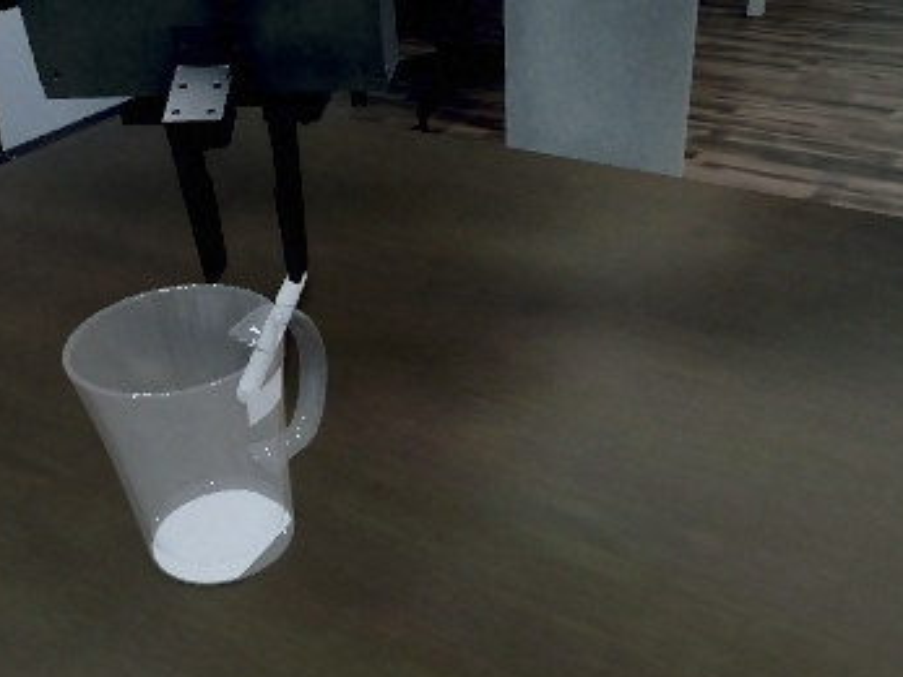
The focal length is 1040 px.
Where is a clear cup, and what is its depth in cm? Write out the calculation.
Position in the image: (199, 378)
Opposite edges: (163, 289), (283, 550)
Apparent size = √((283 − 163)² + (550 − 289)²) = 287 px
True size ≈ 11.9 cm
Distance = focal length × true size ÷ apparent size = 1040 × 11.9 ÷ 287 = 43.1 cm
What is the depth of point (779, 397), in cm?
52.0
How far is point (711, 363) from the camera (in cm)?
54.8
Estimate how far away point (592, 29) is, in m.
0.80
